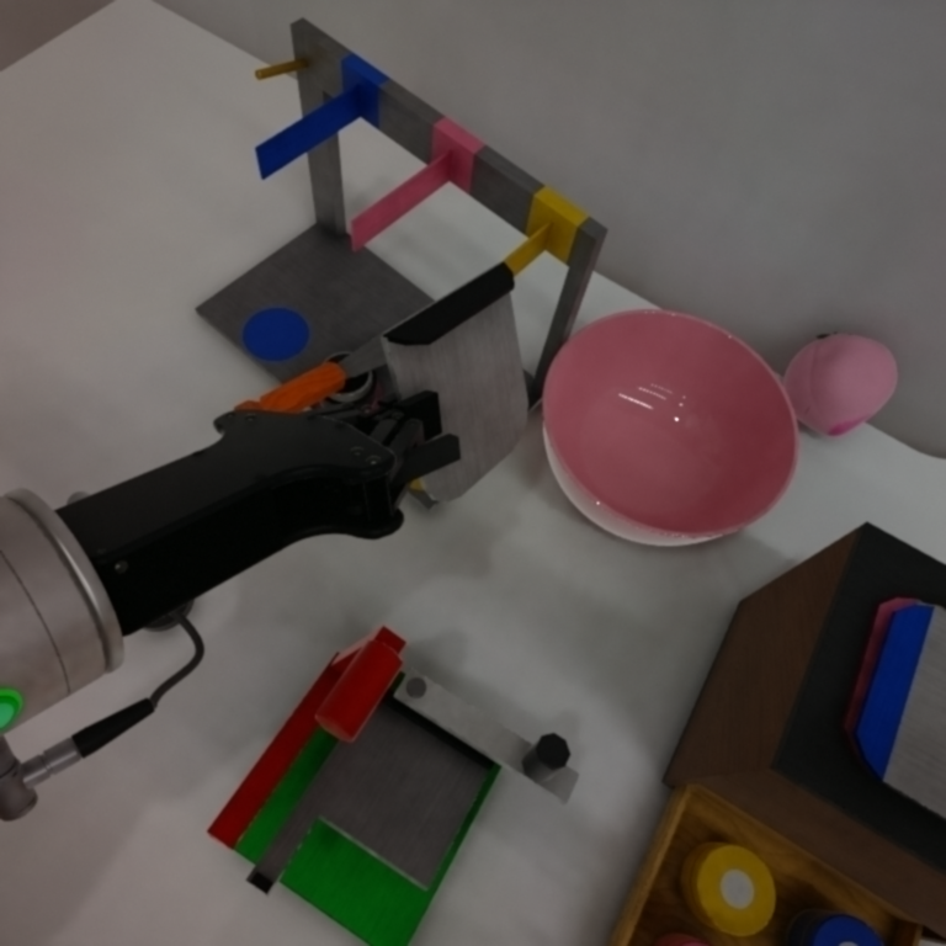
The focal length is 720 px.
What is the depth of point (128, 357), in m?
0.476
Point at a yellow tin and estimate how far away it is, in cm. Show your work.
Pixel: (733, 878)
Edges: (679, 889), (774, 889)
Span in pixels = 774 - 679 = 95 px
Actual span ≈ 4.4 cm
Distance from the camera = focal length * actual span / span in pixels = 720 * 4.4 / 95 = 33.3 cm
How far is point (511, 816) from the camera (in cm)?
37.9
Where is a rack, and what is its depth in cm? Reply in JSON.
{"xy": [347, 297], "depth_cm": 50.4}
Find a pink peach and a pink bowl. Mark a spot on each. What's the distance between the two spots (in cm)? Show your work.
Pink peach: pixel (835, 363), depth ≈ 45.6 cm
Pink bowl: pixel (641, 407), depth ≈ 48.3 cm
Offset across the image ≈ 12.0 cm
Depth offset = 48.3 - 45.6 = 2.7 cm
Straight-line distance = sqrt(offset across the image^2 + depth offset^2) = sqrt(12.0^2 + 2.7^2) = 12.3 cm
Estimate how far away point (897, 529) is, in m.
0.477
